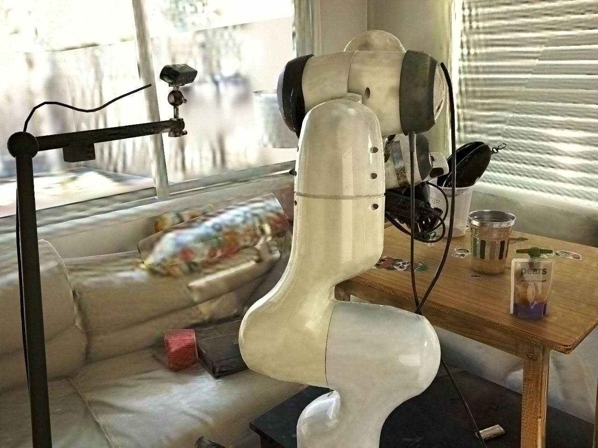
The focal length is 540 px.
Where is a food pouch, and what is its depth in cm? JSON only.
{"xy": [539, 276], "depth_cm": 96.6}
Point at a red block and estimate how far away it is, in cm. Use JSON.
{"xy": [180, 339], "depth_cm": 190.5}
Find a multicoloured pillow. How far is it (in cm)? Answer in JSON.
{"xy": [183, 243], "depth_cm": 224.3}
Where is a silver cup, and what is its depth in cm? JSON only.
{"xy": [490, 231], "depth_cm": 114.1}
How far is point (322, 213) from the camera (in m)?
0.612
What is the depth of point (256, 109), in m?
2.527
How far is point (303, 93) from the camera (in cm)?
67.9
